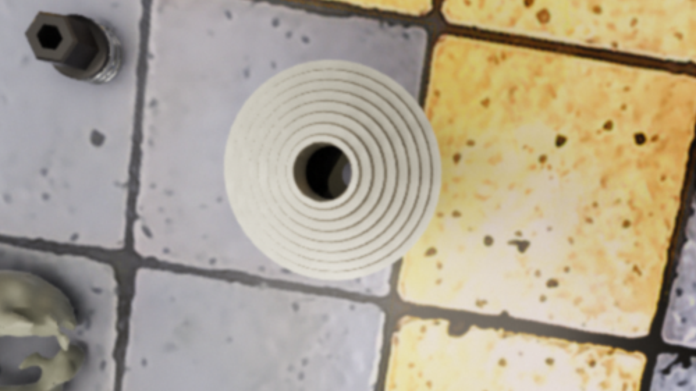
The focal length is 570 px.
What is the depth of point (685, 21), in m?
0.304
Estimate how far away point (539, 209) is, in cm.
31.9
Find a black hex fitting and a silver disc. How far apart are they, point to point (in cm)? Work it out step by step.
Black hex fitting: pixel (78, 49), depth ≈ 27.7 cm
Silver disc: pixel (269, 178), depth ≈ 18.4 cm
Gap across the image ≈ 14.3 cm
Depth gap = 27.7 - 18.4 = 9.3 cm
Total distance = √(gap across the image² + depth gap²) = √(14.3² + 9.3²) = 17.1 cm
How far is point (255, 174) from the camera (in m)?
0.188
